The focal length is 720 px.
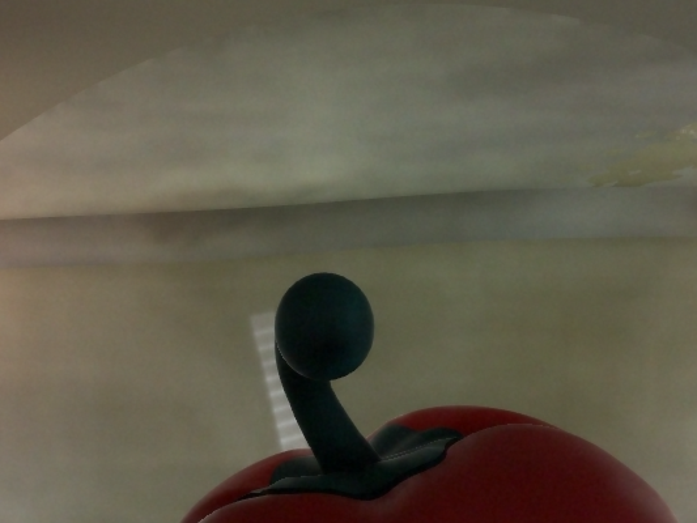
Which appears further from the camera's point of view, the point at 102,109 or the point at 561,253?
the point at 561,253

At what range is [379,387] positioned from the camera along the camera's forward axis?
0.15 m

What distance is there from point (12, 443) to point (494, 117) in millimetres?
127

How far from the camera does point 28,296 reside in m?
0.15

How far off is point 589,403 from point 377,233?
55mm

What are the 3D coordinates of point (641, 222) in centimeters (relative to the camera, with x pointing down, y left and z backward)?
(-0.8, -5.9, -14.5)

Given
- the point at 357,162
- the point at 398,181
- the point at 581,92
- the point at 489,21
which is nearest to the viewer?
the point at 489,21

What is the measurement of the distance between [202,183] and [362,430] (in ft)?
0.21

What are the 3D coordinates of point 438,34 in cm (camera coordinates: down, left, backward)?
(-1.6, -0.6, -5.0)

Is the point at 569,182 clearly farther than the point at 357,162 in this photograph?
Yes

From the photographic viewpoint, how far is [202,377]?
15.1 centimetres

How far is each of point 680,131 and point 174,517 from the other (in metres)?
0.12

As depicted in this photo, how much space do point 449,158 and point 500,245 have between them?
5.0 cm

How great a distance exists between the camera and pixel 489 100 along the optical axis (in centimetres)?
7.0

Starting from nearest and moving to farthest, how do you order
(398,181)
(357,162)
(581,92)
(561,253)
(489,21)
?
(489,21)
(581,92)
(357,162)
(398,181)
(561,253)

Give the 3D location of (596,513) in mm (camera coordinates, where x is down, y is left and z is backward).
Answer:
(22, -22, -63)

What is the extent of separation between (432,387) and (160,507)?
0.06 metres

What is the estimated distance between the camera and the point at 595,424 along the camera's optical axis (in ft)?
0.48

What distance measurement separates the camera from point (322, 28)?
0.158 ft

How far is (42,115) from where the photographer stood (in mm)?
69

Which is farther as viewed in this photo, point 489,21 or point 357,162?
point 357,162

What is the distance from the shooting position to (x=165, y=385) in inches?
5.97

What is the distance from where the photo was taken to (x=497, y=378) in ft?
0.48
